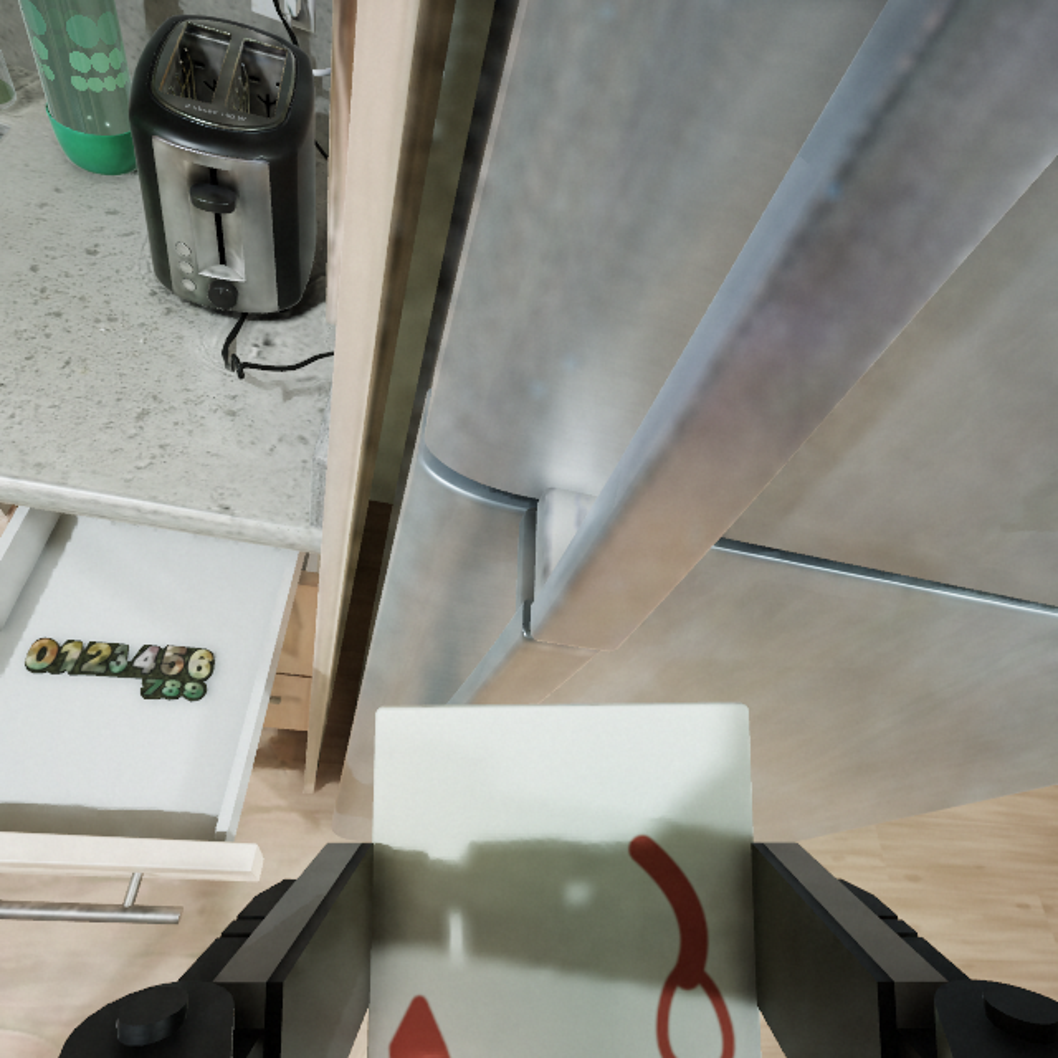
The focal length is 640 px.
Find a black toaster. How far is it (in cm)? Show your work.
Position in the image: (223, 243)
Opposite edges: (222, 18), (222, 309)
Span in the image = 309 − 18 = 291 px
Actual span ≈ 28.5 cm
Distance = focal length × actual span / span in the image = 640 × 28.5 / 291 = 62.7 cm
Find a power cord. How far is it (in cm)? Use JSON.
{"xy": [240, 366], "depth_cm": 57.1}
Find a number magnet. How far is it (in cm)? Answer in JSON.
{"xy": [169, 678], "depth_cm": 60.1}
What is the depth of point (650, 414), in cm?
16.6
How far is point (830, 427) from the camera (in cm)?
23.0
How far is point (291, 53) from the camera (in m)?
0.65
